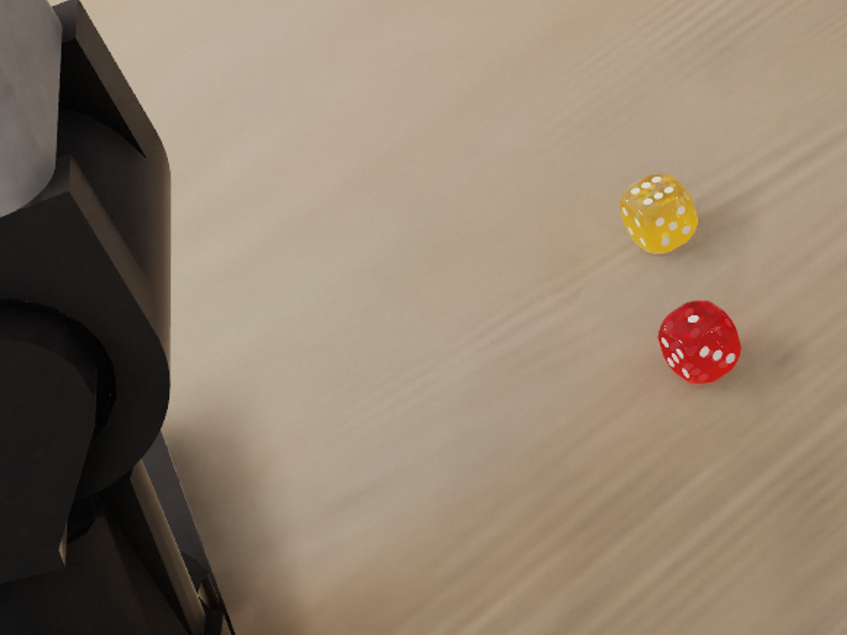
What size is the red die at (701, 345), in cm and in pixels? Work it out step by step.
Actual size ≈ 1.9 cm
Endpoints: (676, 308), (722, 376)
Size in pixels = sqrt((722 - 676)^2 + (376 - 308)^2) = 82 px
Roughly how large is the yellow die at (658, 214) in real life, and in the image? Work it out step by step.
Actual size ≈ 1.9 cm
Endpoints: (641, 178), (675, 247)
Size in pixels = sqrt((675 - 641)^2 + (247 - 178)^2) = 77 px
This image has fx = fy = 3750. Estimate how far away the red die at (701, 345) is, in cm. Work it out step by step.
Depth = focal length * actual size / size in pixels = 3750 * 1.9 / 82 = 86.9 cm
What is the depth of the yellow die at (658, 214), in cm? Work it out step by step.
Depth = focal length * actual size / size in pixels = 3750 * 1.9 / 77 = 92.5 cm
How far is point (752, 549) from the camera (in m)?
0.805
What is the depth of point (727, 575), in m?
0.799
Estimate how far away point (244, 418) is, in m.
0.878
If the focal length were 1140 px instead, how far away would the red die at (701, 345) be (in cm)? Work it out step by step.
Depth = focal length * actual size / size in pixels = 1140 * 1.9 / 82 = 26.4 cm
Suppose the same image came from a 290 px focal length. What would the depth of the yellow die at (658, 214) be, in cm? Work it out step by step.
Depth = focal length * actual size / size in pixels = 290 * 1.9 / 77 = 7.2 cm
